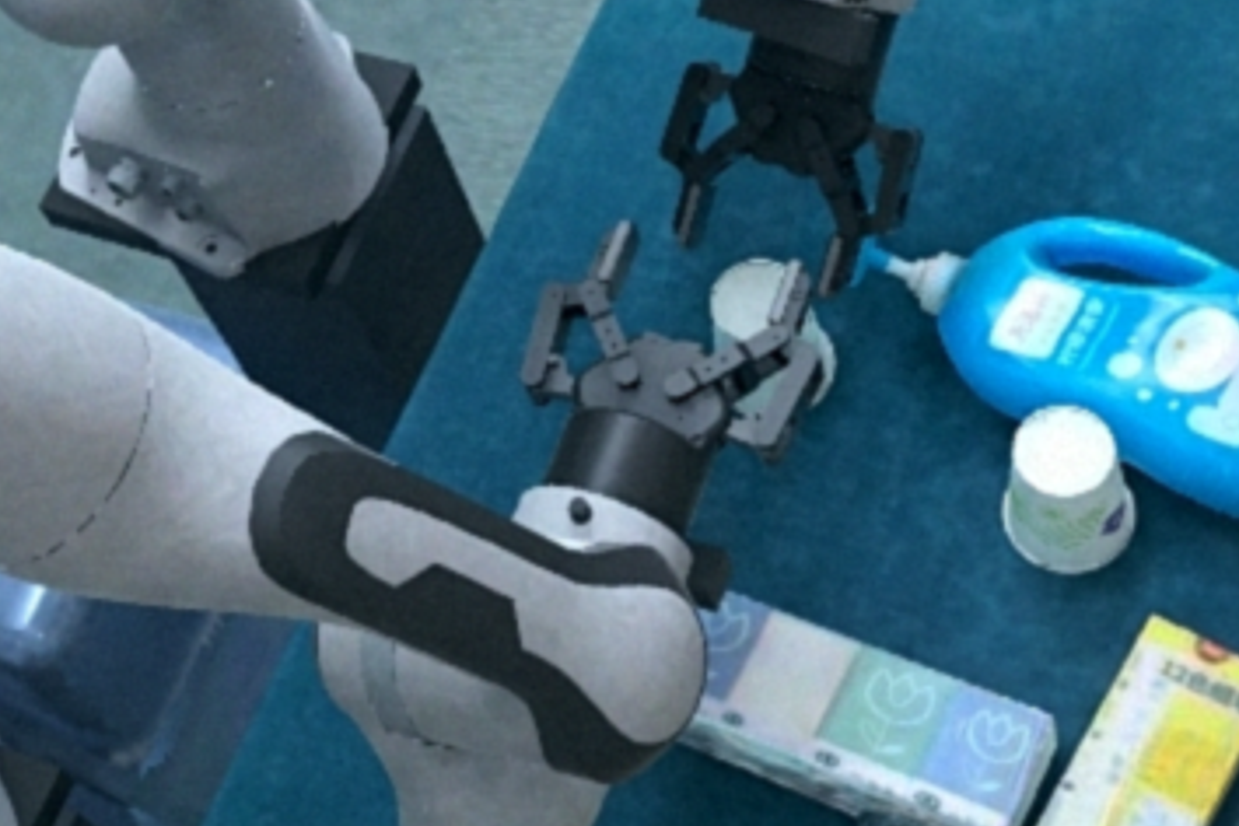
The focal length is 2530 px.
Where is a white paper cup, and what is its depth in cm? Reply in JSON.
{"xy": [1065, 463], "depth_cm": 135.2}
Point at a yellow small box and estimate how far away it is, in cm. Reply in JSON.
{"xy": [1149, 775], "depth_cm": 131.0}
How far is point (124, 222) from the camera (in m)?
1.64
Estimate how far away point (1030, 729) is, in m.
1.31
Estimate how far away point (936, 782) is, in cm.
130.7
